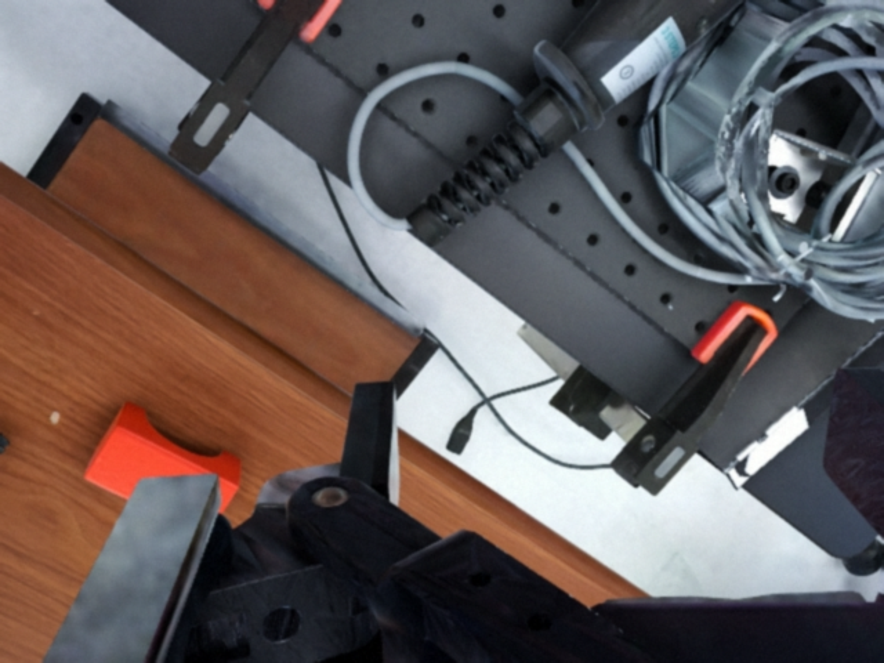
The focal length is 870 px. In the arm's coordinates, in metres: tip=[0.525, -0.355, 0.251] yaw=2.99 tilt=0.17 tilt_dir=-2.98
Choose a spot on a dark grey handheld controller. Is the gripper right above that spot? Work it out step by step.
Dark grey handheld controller: at (710, 160)
Where the gripper would land: (418, 211)
Gap right in the image ≈ 0.125 m
Gap up in the image ≈ 0.018 m
Image right, in the arm's axes = (cos(yaw), sin(yaw)) = (cos(2.99), sin(2.99)) = (-0.989, 0.151)
Image up, in the arm's axes = (-sin(yaw), cos(yaw)) = (-0.151, -0.989)
Move = gap right * image right + gap up * image up = 0.125 * (-0.989, 0.151) + 0.018 * (-0.151, -0.989) = (-0.126, 0.001) m
New position = tip + move = (0.525, -0.355) + (-0.126, 0.001) = (0.399, -0.354) m
Length of the move = sqrt((-0.126)^2 + 0.001^2) = 0.126 m
Lined up (within 0.02 m)? 0.126 >= 0.02, so no
